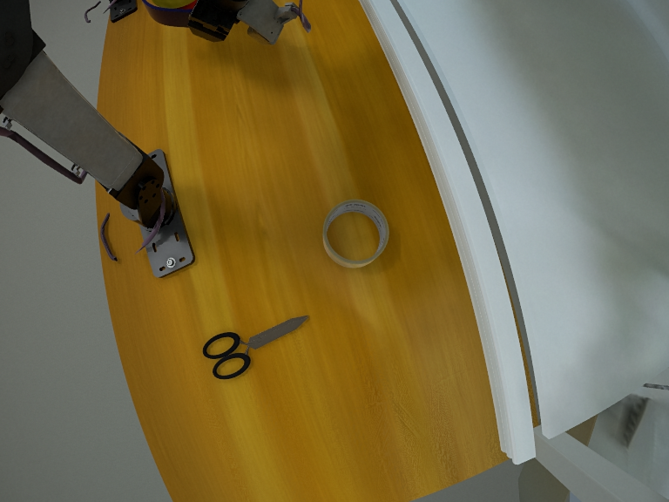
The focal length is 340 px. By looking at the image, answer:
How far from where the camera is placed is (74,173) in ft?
0.868

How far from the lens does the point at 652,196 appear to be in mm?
319

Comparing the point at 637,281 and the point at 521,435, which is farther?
the point at 637,281

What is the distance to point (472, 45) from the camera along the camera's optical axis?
1.201ft

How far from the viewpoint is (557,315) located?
1.041ft

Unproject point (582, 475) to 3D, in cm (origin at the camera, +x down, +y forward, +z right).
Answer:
(21.8, 21.4, 24.1)

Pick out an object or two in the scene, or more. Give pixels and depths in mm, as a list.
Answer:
- scissors (292,322): 449 mm
- clear tape roll (373,215): 460 mm

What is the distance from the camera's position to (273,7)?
380 mm

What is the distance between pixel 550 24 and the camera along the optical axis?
1.190 feet

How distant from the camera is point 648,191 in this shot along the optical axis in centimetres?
32.1

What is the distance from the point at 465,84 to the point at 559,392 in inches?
15.09

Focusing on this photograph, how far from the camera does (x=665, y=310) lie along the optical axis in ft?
0.981

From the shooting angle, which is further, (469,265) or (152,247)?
(152,247)

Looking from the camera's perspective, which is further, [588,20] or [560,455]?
[588,20]

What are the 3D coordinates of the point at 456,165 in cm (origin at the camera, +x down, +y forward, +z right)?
(-9.0, 33.3, 12.8)

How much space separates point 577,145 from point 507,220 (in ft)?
0.513

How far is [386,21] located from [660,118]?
46.4cm

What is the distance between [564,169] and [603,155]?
7.8cm
